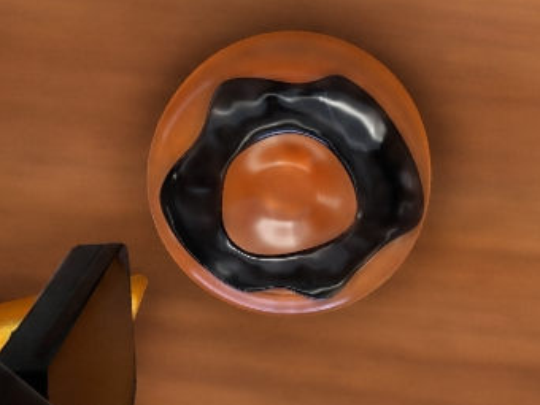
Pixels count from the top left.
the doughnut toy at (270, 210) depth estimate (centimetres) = 29.0
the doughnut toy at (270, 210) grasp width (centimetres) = 5.8
